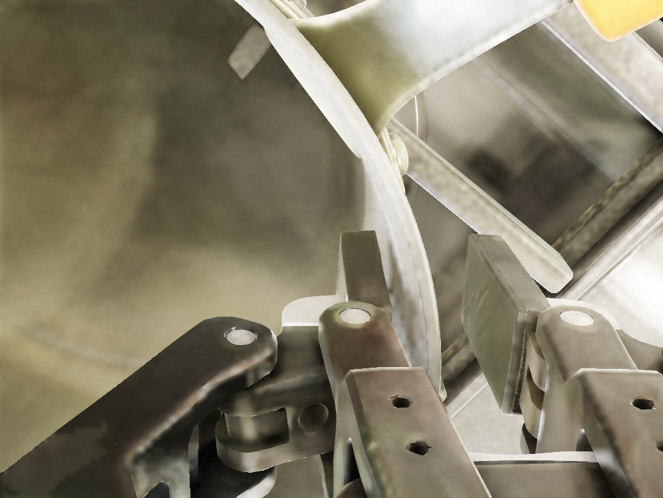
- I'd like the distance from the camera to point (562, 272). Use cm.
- The image puts point (562, 272) at a depth of 25.0 cm.
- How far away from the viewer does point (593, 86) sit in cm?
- The distance from the camera to point (593, 86) comes out to 25.6 cm.
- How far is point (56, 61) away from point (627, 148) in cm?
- The distance from point (56, 61) to point (627, 148) is 19.0 cm.
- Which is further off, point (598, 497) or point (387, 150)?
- Seen from the camera, of point (598, 497) and point (387, 150) the further one is point (387, 150).
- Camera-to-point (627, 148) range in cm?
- The distance from the camera to point (627, 148) comes out to 27.3 cm.
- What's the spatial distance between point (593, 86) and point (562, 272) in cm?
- Straight-line distance, point (593, 86) to point (562, 272): 6.2 cm.
